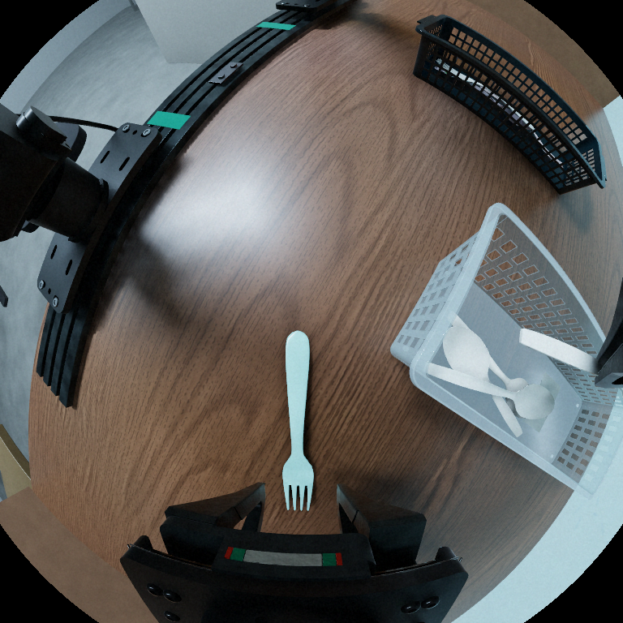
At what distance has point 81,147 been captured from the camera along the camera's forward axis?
530 mm

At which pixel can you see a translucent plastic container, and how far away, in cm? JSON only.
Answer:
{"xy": [448, 301], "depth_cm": 12.1}

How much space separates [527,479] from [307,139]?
1.552ft

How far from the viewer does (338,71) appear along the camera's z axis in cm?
22.0

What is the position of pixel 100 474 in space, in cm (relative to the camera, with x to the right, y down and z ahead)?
(-25.4, 19.7, 19.4)

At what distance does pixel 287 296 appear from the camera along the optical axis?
206 millimetres

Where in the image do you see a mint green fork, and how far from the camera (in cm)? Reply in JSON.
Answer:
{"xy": [296, 393], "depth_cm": 19.4}

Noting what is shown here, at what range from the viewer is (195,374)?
0.664 ft

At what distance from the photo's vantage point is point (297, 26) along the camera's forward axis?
214 mm

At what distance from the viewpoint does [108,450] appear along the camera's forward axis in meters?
0.196

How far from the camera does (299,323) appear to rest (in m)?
0.205

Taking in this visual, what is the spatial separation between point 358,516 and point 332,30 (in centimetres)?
52.9

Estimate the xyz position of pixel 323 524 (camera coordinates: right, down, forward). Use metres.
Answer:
(0.012, 0.210, 0.196)

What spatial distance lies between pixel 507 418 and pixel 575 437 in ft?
0.653

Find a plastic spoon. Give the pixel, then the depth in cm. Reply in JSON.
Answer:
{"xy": [533, 398], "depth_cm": 18.5}

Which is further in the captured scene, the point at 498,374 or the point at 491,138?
the point at 491,138

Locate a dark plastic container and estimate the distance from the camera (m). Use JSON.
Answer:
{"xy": [423, 70], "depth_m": 0.222}

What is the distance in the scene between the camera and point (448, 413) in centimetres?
20.3

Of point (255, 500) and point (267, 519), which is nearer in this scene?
point (255, 500)

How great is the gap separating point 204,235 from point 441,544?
428 millimetres
